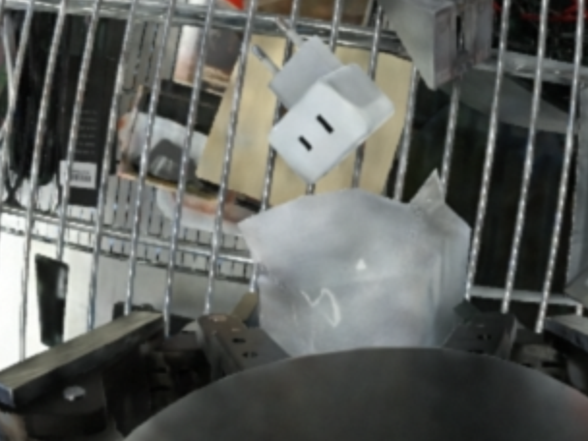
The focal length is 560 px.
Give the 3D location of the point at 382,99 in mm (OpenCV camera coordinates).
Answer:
(36, -49, 223)

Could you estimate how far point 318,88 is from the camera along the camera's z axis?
0.207m

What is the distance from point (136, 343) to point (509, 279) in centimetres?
18.5

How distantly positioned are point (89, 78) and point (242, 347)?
704mm

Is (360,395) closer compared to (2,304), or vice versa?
(360,395)

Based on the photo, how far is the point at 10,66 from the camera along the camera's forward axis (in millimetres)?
660

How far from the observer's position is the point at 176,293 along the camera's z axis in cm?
98.5

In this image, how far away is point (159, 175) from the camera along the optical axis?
0.610 metres

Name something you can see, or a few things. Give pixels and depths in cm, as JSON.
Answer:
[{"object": "white power adapter", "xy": [318, 124], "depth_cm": 21.5}]

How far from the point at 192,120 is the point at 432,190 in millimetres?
142

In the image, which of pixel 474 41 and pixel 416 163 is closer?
pixel 474 41

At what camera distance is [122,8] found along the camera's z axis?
264 mm

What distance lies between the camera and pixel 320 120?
0.700ft

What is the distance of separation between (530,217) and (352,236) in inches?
18.80

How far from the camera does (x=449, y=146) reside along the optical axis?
246 mm

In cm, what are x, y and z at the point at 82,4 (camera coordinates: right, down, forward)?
(-11.2, -10.8, 26.1)

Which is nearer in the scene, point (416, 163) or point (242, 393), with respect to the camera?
point (242, 393)

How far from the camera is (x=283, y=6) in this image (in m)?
0.518
